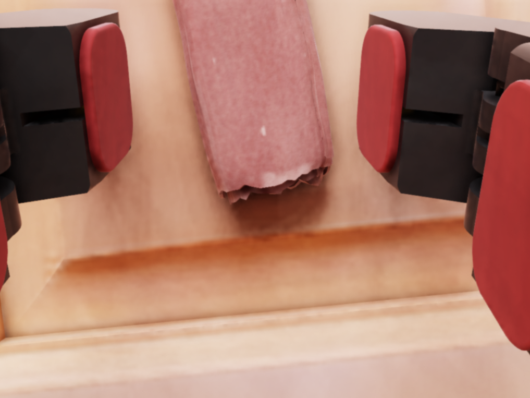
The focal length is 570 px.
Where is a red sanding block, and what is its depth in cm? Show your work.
Pixel: (260, 67)
Endpoints: (193, 104), (323, 78)
Size in the image = sqrt((323 - 193)^2 + (104 - 78)^2) = 133 px
Real size: about 3.9 cm
Depth = focal length * real size / size in the image = 570 * 3.9 / 133 = 16.7 cm
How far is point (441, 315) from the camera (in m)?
0.183
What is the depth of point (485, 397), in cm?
17.9
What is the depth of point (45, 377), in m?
0.178
